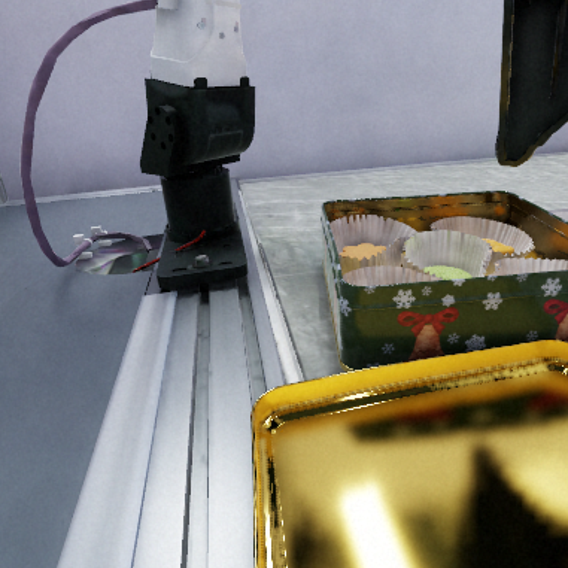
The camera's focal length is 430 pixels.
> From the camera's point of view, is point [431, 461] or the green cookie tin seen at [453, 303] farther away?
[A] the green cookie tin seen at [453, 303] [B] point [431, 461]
[A]
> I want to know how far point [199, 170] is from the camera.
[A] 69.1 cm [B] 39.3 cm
[B]
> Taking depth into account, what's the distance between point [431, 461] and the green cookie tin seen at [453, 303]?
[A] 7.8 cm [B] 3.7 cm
[A]
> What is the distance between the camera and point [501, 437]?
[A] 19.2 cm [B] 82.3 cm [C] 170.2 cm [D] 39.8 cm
[A]
